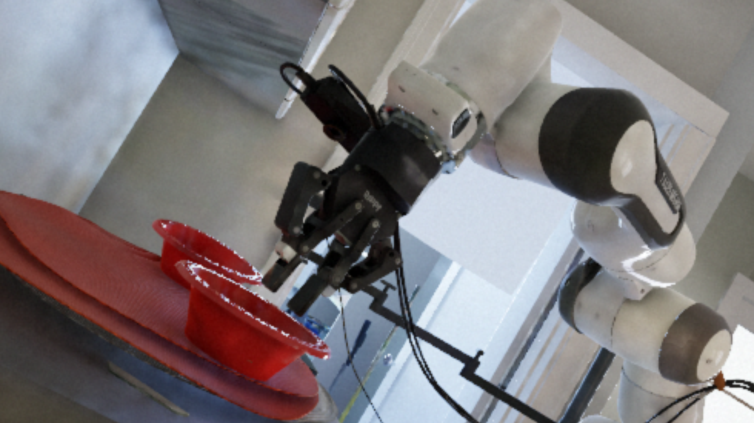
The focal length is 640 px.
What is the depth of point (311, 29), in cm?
81.6
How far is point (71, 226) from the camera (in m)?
0.685
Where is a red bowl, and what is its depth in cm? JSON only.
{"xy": [251, 329], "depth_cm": 48.5}
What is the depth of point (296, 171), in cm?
52.6
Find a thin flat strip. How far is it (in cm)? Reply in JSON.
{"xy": [159, 397], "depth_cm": 42.4}
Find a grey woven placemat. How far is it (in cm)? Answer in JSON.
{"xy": [322, 413], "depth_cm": 59.3}
